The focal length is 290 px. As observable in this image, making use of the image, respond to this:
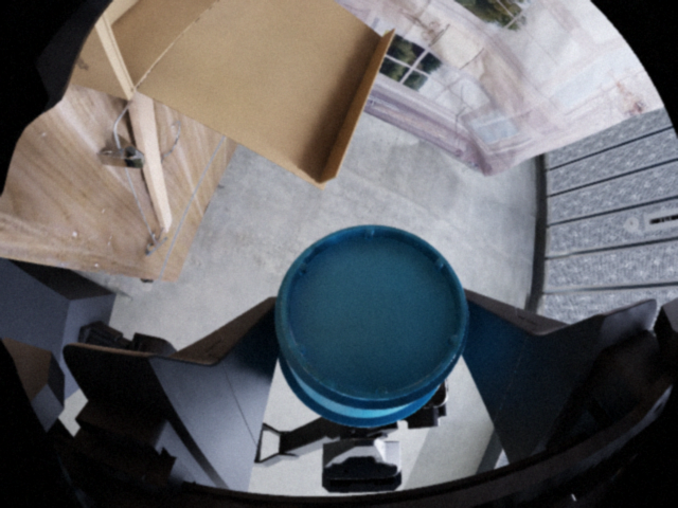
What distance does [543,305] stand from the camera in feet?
3.904

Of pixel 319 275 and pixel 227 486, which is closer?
pixel 227 486

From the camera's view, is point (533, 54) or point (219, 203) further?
point (219, 203)

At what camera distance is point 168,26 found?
0.411 feet

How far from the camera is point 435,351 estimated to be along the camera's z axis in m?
0.077

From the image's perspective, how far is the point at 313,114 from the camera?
18.3 cm

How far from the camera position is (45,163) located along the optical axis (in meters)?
0.118

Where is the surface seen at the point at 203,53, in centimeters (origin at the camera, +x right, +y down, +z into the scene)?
(-8.8, -13.0, 13.9)

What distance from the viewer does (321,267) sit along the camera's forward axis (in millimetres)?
92

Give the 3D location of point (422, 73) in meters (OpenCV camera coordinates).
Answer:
(0.247, -0.537, 0.709)

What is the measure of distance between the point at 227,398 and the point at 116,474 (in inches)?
1.32

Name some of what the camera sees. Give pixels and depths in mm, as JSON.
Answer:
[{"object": "blue cup", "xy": [404, 334], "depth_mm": 80}, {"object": "wooden trouser hanger", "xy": [144, 123], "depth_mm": 215}]

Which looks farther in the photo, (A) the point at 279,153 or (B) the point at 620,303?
(B) the point at 620,303

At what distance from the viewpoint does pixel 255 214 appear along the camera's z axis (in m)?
0.879

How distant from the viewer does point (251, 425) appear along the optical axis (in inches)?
2.77

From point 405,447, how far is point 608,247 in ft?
4.241

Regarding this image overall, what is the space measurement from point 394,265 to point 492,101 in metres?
0.842

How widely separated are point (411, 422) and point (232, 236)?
0.767 m
